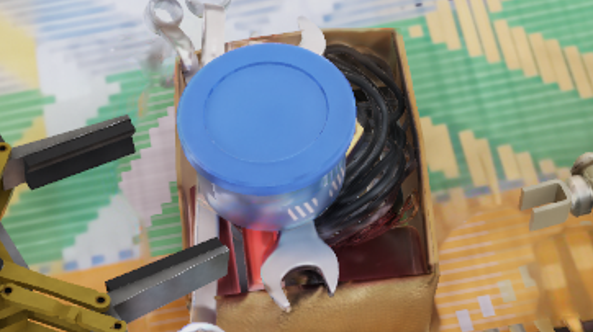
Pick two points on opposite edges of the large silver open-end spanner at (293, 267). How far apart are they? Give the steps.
True span ≈ 4.5 cm
Opposite edges: (262, 279), (335, 253)
Span in the image = sqrt((335 - 262)^2 + (279 - 253)^2) = 77 px
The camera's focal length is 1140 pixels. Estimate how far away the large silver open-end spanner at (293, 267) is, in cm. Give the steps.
Distance = focal length * true span / span in the image = 1140 * 4.5 / 77 = 66.6 cm
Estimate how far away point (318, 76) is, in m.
0.64
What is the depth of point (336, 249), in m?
0.68
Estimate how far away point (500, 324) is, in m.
0.72
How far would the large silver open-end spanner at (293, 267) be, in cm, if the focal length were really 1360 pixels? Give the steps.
Distance = focal length * true span / span in the image = 1360 * 4.5 / 77 = 79.5 cm
